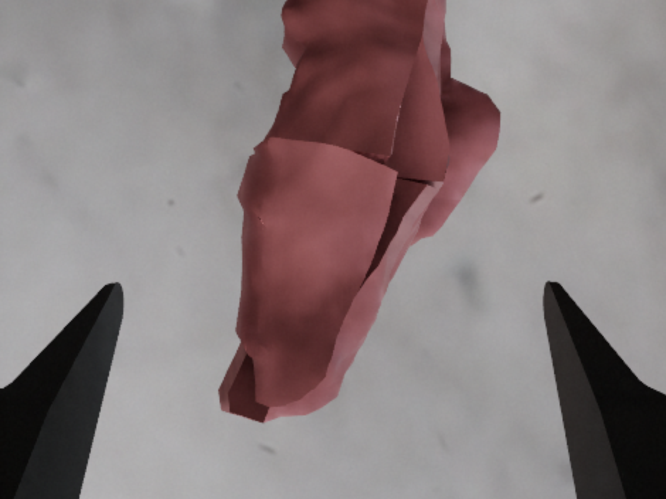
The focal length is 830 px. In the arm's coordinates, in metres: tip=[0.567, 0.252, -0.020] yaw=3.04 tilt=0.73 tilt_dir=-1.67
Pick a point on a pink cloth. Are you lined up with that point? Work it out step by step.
Pink cloth: pixel (397, 129)
Going straight down, the gripper lands at: (334, 278)
Error right in the picture ≈ 0.010 m
Error up in the picture ≈ 0.027 m
Picture right, in the arm's axes = (cos(yaw), sin(yaw)) = (cos(3.04), sin(3.04)) = (-0.995, 0.101)
Picture up, in the arm's axes = (-sin(yaw), cos(yaw)) = (-0.101, -0.995)
Move = error right · picture right + error up · picture up = 0.010 · (-0.995, 0.101) + 0.027 · (-0.101, -0.995) = (-0.013, -0.026) m
Target = tip + move = (0.567, 0.252) + (-0.013, -0.026) = (0.554, 0.226) m
Distance to move = √((-0.013)² + (-0.026)²) = 0.029 m
Lined up (within 0.02 m)? 0.029 ≥ 0.02, so no
